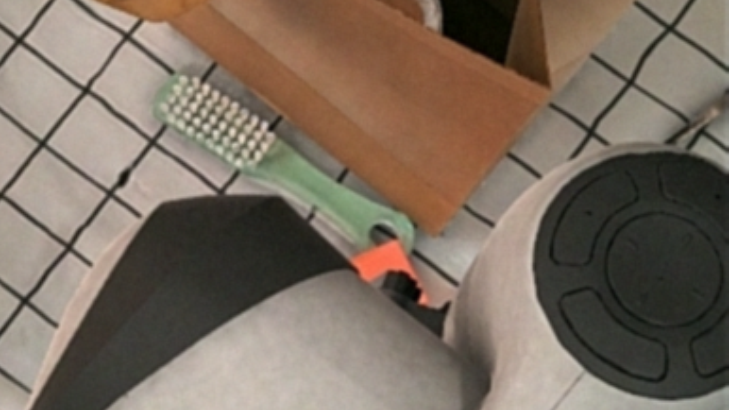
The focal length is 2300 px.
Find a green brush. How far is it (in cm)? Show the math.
Position in the image: (265, 153)
Edges: (159, 87), (411, 250)
Apparent span = sqrt((411 - 159)^2 + (250 - 87)^2) = 300 px
True span: about 16.8 cm
Distance from the camera = focal length * true span / apparent span = 2300 * 16.8 / 300 = 128.8 cm
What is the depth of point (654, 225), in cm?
61.3
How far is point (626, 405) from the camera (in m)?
0.602
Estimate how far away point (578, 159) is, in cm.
63.2
